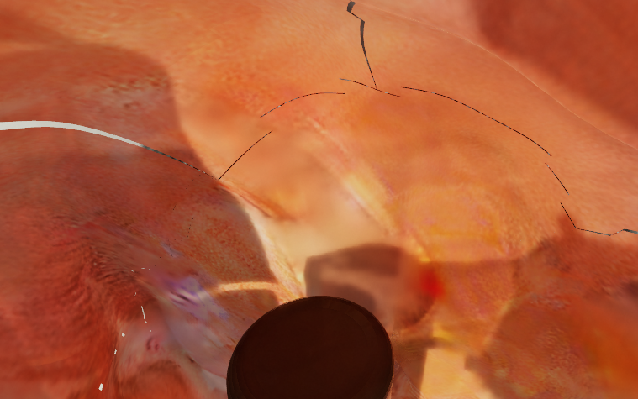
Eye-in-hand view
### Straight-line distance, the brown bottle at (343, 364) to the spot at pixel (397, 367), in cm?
It's about 5.2 cm.

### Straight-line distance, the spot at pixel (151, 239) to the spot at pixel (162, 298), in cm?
It's about 4.8 cm.

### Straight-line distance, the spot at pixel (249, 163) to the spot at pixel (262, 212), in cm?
It's about 2.3 cm.

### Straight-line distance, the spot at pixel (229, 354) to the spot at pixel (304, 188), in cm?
It's about 10.8 cm.

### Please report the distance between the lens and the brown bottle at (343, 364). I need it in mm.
Maybe 88 mm.

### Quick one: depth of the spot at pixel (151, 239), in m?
About 0.132 m.

